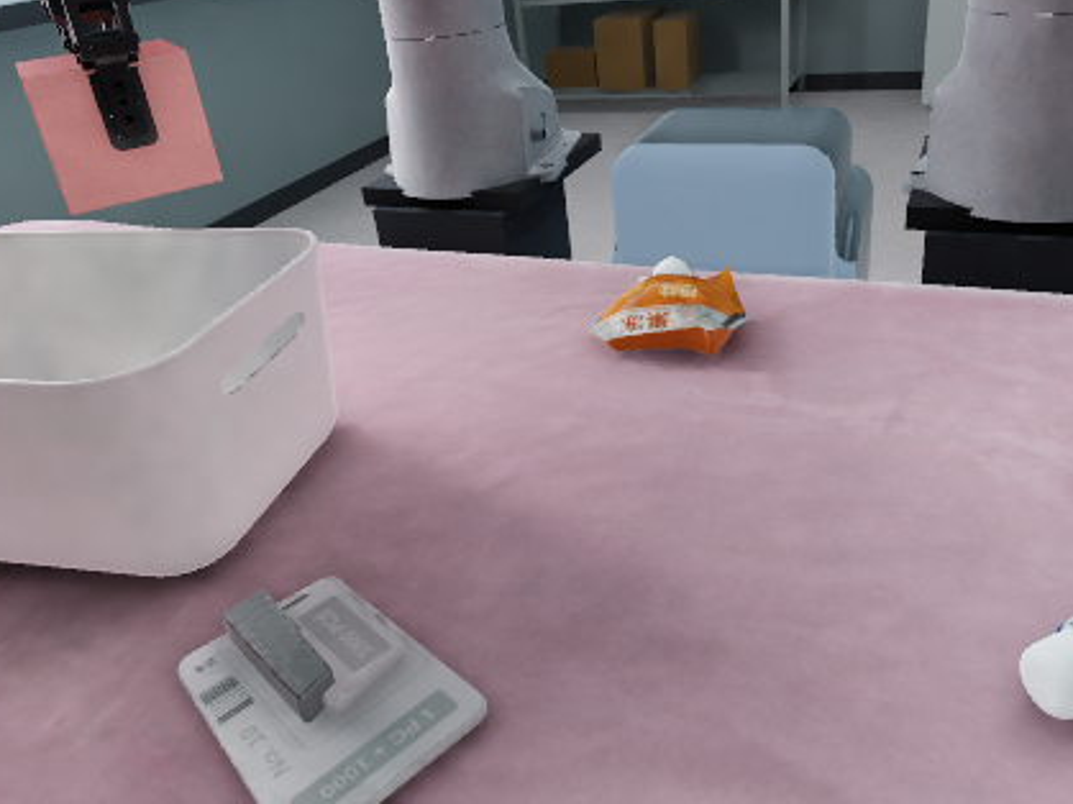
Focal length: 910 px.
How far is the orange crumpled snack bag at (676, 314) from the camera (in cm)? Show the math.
True span: about 9.3 cm
Opposite edges: (594, 321), (744, 310)
Apparent span = sqrt((744 - 594)^2 + (321 - 310)^2) = 150 px
Distance from the camera = focal length * true span / apparent span = 910 * 9.3 / 150 = 56.4 cm
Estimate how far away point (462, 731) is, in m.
0.315
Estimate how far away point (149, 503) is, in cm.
37.6
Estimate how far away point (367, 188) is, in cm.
87.8
